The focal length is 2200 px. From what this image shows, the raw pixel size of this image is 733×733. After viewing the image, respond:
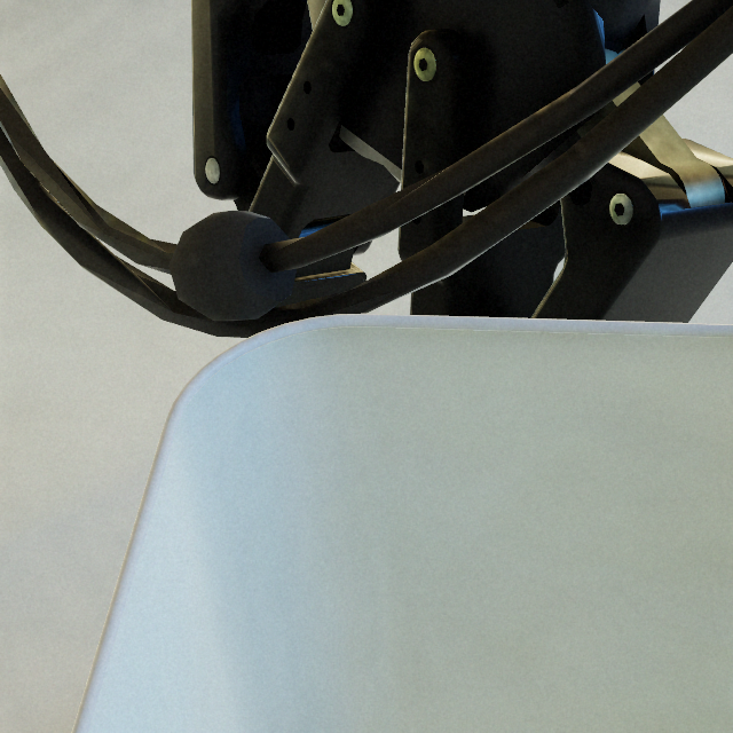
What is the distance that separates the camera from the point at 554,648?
358mm

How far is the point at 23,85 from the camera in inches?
26.62

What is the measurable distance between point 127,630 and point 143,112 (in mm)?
393

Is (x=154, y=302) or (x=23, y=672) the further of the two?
(x=23, y=672)

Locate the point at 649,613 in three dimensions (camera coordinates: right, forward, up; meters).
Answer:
(0.045, 0.350, -0.039)

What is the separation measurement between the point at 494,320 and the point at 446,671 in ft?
0.241

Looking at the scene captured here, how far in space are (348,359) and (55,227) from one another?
0.085m

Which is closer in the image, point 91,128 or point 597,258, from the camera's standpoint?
point 597,258

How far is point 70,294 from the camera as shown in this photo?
0.594m

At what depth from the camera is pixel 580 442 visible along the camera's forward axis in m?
0.331

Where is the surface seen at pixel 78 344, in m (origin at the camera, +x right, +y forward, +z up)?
(-0.076, 0.578, 0.006)

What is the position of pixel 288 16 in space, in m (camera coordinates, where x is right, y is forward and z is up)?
(-0.016, 0.451, 0.072)

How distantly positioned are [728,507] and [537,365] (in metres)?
0.039

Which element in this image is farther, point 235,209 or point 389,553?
point 235,209

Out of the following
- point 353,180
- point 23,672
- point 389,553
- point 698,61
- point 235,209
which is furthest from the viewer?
point 235,209

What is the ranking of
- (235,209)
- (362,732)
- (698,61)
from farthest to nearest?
(235,209) > (362,732) > (698,61)

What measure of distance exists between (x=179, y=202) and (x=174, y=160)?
0.068 feet

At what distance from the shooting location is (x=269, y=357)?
32.3cm

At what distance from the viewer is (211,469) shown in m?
0.322

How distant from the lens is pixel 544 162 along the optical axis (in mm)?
390

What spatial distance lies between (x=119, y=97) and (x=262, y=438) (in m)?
0.356

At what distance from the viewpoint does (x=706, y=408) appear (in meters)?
0.324

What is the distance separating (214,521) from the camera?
1.071 ft
